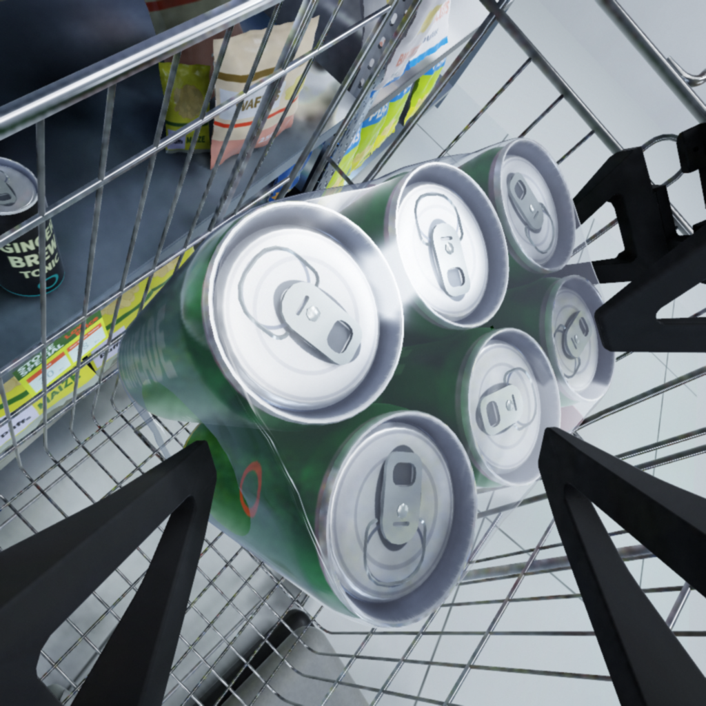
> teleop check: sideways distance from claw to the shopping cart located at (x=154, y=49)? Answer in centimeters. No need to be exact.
8 centimeters left
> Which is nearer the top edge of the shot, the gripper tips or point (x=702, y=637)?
the gripper tips
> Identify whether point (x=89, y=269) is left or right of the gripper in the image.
left
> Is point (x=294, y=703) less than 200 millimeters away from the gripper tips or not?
no
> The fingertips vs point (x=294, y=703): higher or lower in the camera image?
higher
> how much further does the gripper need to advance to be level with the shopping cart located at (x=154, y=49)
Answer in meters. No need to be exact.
approximately 0.10 meters
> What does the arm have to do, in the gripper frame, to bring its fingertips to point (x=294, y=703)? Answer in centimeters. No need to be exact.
6 centimeters left, then 39 centimeters down, then 8 centimeters forward
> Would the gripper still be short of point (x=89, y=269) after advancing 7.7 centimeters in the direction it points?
yes
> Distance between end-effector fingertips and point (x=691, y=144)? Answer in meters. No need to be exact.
approximately 0.21 meters
